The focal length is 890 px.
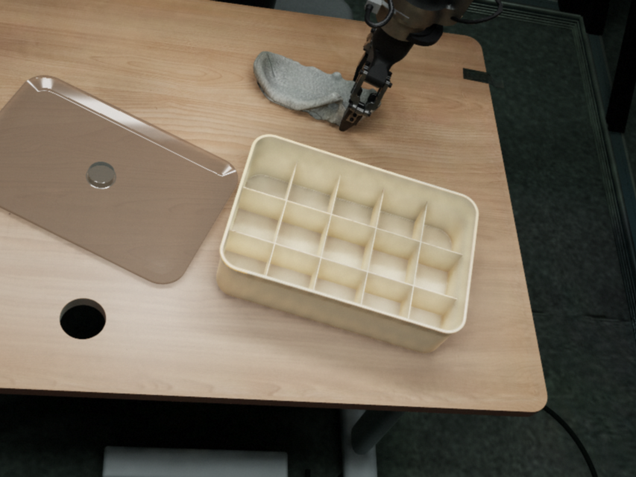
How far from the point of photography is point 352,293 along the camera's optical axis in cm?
106.5

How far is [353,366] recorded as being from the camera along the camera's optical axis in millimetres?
1020

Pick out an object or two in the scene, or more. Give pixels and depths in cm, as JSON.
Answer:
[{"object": "translucent box lid", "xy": [137, 203], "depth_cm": 106.1}, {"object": "cream divided box", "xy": [408, 285], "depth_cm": 103.8}]

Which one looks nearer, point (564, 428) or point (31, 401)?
point (31, 401)

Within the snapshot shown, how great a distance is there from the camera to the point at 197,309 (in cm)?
101.0

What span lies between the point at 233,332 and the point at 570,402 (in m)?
1.02

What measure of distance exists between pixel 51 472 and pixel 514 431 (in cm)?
87.1

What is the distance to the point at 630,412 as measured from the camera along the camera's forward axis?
1.82 meters

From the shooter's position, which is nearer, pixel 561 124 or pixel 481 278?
pixel 481 278

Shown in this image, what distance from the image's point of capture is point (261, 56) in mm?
1190

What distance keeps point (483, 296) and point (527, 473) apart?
722 mm

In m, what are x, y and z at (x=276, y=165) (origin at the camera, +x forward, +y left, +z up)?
(1.105, 0.051, 0.091)

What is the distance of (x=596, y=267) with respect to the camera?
199.2 cm

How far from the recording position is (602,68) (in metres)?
2.26

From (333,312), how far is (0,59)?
0.54m

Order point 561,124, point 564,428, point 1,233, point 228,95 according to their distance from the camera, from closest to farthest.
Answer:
point 1,233 → point 228,95 → point 564,428 → point 561,124

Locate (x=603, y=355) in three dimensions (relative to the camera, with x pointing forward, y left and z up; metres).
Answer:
(1.877, -0.600, -0.245)

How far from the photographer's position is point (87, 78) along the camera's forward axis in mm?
1140
